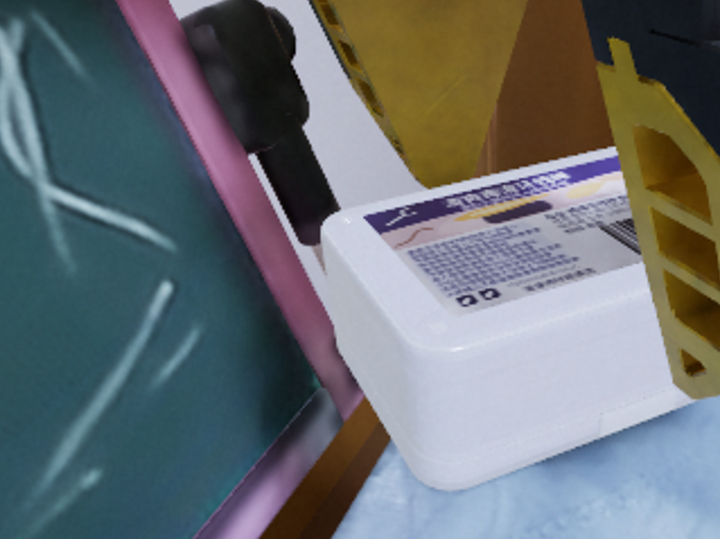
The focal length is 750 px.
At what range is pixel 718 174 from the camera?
0.235 feet

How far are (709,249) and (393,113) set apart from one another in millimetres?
105

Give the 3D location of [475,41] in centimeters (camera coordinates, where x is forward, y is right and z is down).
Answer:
(18.5, 2.9, -5.7)

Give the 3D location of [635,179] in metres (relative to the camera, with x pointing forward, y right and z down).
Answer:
(0.088, 0.033, -0.011)

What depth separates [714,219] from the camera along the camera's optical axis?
3.04 inches

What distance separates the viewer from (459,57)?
0.185 metres

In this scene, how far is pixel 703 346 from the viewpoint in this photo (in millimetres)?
97

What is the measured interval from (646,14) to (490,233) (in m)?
0.085

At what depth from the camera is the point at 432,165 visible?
0.637 feet

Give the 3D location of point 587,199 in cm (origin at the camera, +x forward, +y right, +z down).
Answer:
(16.0, 5.0, -1.5)

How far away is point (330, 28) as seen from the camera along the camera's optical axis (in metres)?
0.187

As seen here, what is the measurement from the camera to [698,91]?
6.7 cm

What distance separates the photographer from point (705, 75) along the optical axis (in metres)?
0.065

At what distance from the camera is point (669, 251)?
0.305 ft
